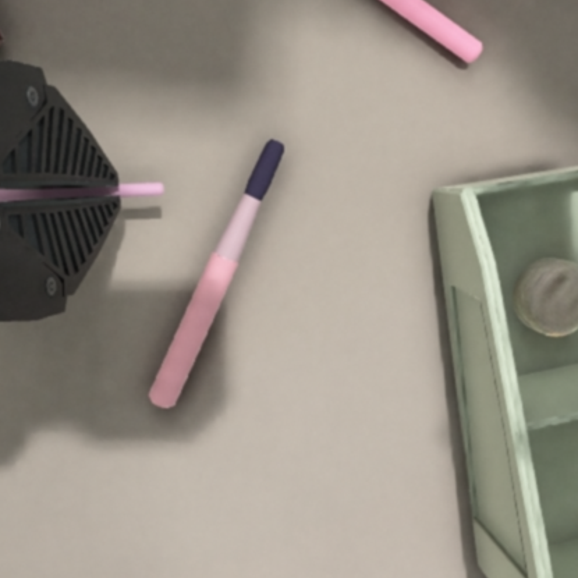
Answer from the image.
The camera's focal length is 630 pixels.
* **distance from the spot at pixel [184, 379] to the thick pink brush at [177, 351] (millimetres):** 12
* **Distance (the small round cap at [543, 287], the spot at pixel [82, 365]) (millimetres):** 186
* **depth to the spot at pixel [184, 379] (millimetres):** 244
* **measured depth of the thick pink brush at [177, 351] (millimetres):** 240
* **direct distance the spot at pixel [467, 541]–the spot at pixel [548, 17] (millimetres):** 227
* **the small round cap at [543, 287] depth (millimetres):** 250
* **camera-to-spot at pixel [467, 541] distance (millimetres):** 280
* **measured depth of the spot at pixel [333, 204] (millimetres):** 249
